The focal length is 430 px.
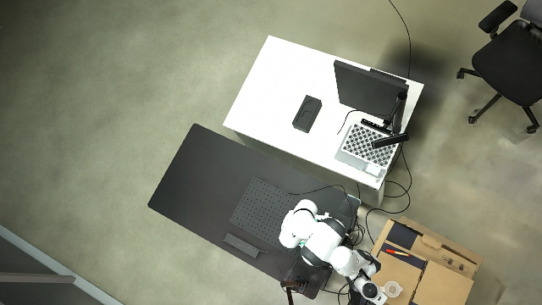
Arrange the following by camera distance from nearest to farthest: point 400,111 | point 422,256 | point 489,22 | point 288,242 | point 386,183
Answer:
point 288,242
point 400,111
point 422,256
point 489,22
point 386,183

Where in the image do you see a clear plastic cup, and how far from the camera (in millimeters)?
[393, 286], 2394 millimeters

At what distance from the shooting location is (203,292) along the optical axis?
3.337 meters

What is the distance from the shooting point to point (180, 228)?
3.530 meters

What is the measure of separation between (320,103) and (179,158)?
976mm

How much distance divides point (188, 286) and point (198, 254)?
0.832ft

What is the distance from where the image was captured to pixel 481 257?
267.4cm

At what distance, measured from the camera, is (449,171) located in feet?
10.474

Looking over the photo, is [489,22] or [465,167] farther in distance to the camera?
[465,167]

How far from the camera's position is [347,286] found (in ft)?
10.231

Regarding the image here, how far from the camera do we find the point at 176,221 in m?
2.691

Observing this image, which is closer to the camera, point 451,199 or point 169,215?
point 169,215

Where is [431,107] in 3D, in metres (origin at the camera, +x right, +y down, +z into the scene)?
(1.244, -0.351, 3.360)

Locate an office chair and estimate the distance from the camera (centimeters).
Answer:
(506, 56), 280.9 centimeters

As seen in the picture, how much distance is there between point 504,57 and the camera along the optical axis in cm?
281.1

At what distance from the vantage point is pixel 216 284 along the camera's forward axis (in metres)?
3.334

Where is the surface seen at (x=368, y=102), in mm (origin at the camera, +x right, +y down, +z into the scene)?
(567, -292, 2512)

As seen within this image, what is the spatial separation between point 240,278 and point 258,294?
18.8 cm

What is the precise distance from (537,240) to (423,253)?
39.66 inches
